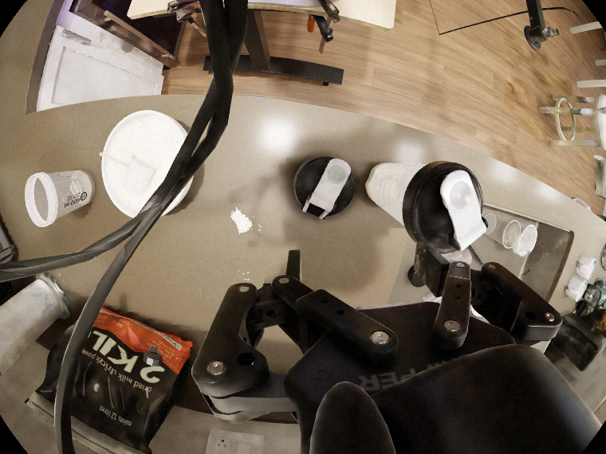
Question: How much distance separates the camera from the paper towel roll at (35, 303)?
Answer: 330 mm

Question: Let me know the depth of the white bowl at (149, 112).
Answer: 275 mm

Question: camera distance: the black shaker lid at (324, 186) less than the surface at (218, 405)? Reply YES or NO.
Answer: NO

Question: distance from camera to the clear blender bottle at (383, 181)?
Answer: 312 mm

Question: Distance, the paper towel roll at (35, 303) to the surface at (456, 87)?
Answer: 2116 mm

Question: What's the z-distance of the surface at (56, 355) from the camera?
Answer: 261 mm

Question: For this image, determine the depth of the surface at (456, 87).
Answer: 1162 mm

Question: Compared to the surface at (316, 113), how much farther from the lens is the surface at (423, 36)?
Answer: 705 mm

